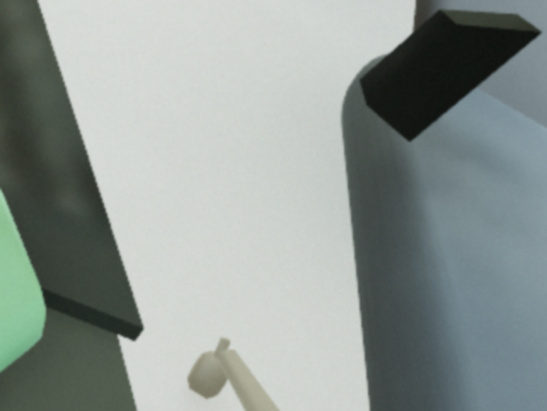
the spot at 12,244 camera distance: 4.2 inches
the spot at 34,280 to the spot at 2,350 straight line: 0.5 inches
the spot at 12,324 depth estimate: 4.1 inches
